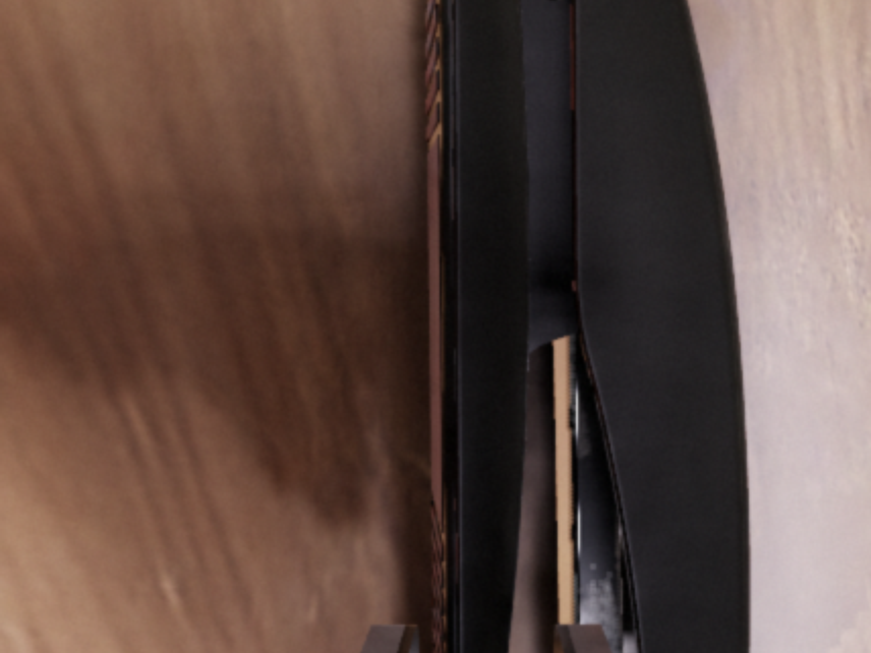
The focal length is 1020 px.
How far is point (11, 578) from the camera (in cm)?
19.1
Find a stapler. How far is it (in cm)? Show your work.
Pixel: (524, 112)
Edges: (431, 429), (746, 425)
Apparent span = √((746 - 431)² + (429 - 425)²) = 315 px
Actual span ≈ 4.9 cm
Distance from the camera = focal length · actual span / apparent span = 1020 · 4.9 / 315 = 15.9 cm
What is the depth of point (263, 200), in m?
0.180
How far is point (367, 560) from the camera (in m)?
0.193
